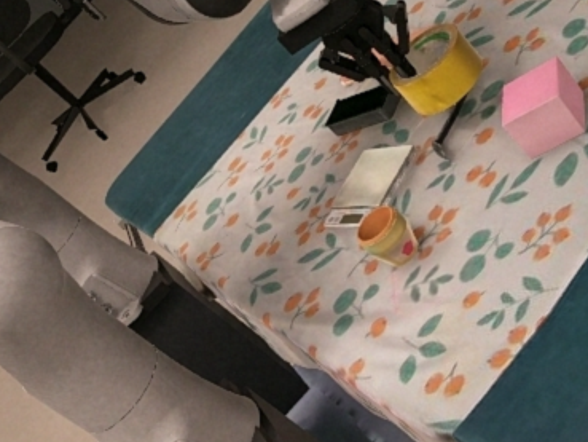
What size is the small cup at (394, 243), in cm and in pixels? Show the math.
Actual size ≈ 7.2 cm
Opposite edges: (366, 215), (410, 259)
Size in pixels = √((410 - 366)² + (259 - 215)²) = 62 px
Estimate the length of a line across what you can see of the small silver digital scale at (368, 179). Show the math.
Actual size ≈ 12.6 cm
Opposite edges: (346, 229), (395, 147)
Size in pixels = √((395 - 346)² + (229 - 147)²) = 96 px
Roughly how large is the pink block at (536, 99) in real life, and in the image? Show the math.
Actual size ≈ 8.9 cm
Opposite edges: (523, 75), (562, 143)
Size in pixels = √((562 - 523)² + (143 - 75)²) = 78 px
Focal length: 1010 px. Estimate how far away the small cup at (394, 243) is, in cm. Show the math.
Distance from the camera = focal length × actual size / size in pixels = 1010 × 7.2 / 62 = 117.3 cm
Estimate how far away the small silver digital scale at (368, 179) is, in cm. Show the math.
Distance from the camera = focal length × actual size / size in pixels = 1010 × 12.6 / 96 = 132.6 cm
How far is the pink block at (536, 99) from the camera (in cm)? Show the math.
Distance from the camera = focal length × actual size / size in pixels = 1010 × 8.9 / 78 = 115.2 cm
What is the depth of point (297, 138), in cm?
154.6
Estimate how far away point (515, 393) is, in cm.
91.2
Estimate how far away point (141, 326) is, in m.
1.51
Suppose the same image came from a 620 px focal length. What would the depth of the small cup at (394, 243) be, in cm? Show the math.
Distance from the camera = focal length × actual size / size in pixels = 620 × 7.2 / 62 = 72.0 cm
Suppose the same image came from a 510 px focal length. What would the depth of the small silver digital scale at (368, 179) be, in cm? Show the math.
Distance from the camera = focal length × actual size / size in pixels = 510 × 12.6 / 96 = 66.9 cm
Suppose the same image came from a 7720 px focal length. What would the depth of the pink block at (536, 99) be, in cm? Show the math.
Distance from the camera = focal length × actual size / size in pixels = 7720 × 8.9 / 78 = 880.9 cm
